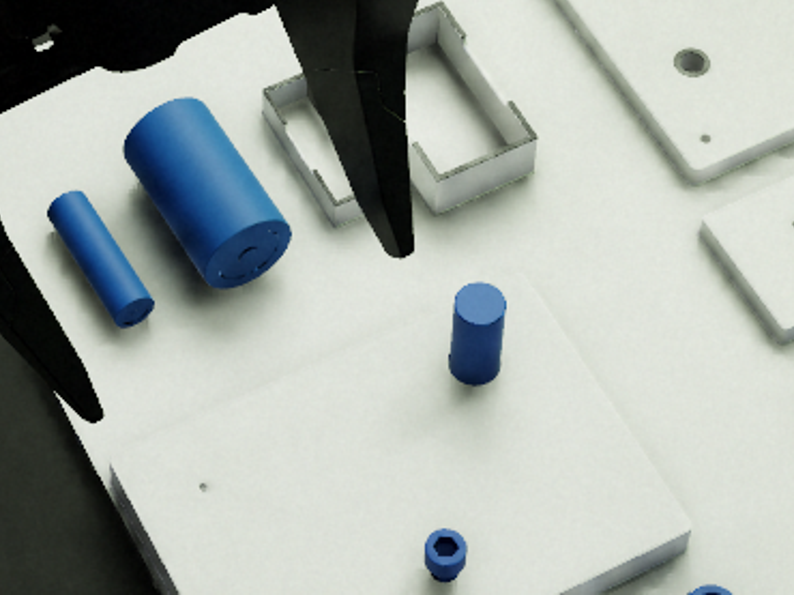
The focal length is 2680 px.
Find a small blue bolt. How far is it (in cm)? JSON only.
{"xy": [451, 544], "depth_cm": 80.3}
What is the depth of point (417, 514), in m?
0.821
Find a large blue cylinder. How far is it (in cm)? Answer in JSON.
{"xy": [192, 157], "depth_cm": 88.0}
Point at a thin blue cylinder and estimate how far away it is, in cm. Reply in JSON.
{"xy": [91, 248], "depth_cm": 88.2}
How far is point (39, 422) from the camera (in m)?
0.868
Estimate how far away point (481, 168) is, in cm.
89.3
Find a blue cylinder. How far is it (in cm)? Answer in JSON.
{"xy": [486, 325], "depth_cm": 81.9}
